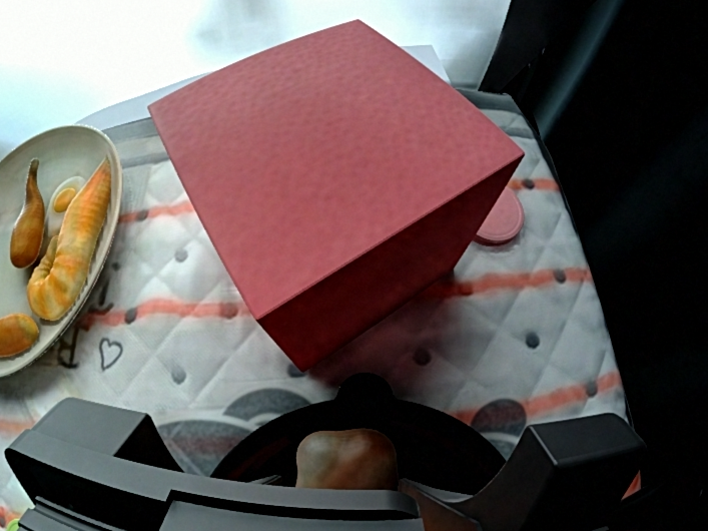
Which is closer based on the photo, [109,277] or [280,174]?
[280,174]

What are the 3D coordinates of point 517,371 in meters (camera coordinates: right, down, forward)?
(0.087, 0.056, 0.178)

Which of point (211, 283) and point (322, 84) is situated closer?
point (322, 84)

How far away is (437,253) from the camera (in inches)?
5.74

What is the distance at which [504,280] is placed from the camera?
7.84 inches

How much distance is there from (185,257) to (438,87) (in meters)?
0.163

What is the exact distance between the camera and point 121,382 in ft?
0.554

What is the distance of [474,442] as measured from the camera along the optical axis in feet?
0.490

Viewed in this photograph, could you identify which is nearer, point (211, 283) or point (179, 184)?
point (211, 283)

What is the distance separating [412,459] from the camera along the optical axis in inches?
6.21

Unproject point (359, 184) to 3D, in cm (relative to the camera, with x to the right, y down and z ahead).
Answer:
(0.1, -2.3, 10.4)

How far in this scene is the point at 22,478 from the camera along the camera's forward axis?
3.3cm

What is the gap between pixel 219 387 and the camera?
6.75 inches

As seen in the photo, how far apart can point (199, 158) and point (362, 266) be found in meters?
0.062

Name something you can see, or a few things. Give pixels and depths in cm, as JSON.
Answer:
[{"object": "pink cube", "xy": [324, 191], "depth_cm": 10.2}, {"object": "brown chicken", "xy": [33, 205], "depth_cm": 19.0}, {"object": "orange striped shrimp", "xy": [78, 241], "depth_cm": 18.0}]

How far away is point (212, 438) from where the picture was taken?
16.1cm

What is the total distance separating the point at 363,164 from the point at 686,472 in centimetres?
23.2

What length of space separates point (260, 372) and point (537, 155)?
0.768ft
